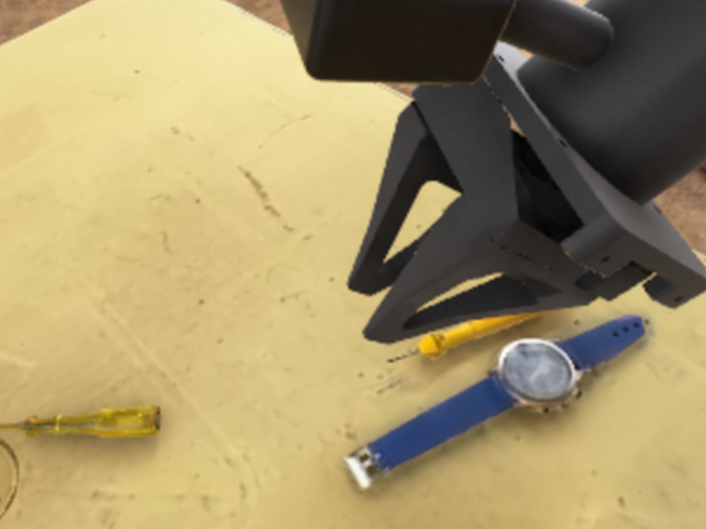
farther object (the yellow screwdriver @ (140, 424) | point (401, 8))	the yellow screwdriver @ (140, 424)
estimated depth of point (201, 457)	25.0 cm
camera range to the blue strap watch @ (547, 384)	26.0 cm
